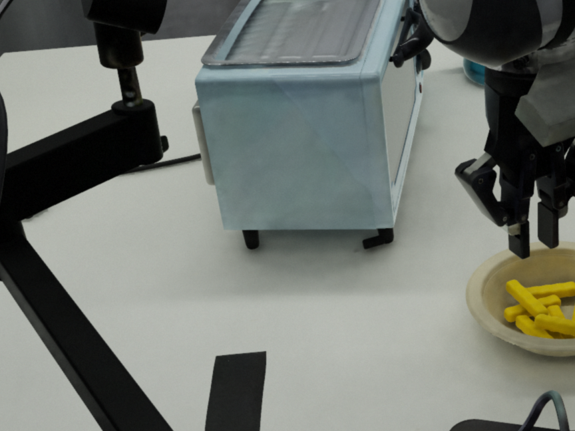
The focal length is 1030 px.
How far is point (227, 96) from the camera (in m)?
0.991
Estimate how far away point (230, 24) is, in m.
1.090
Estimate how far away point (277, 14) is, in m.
1.132
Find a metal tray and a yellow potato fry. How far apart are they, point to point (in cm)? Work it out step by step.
Metal tray: at (339, 12), depth ~ 112.3 cm
Yellow potato fry: at (514, 287), depth ~ 93.6 cm
Difference across the image ~ 32.2 cm
Depth difference = 112.3 - 93.6 = 18.7 cm
Straight-line distance = sqrt(difference across the image**2 + depth difference**2) = sqrt(32.2**2 + 18.7**2) = 37.2 cm
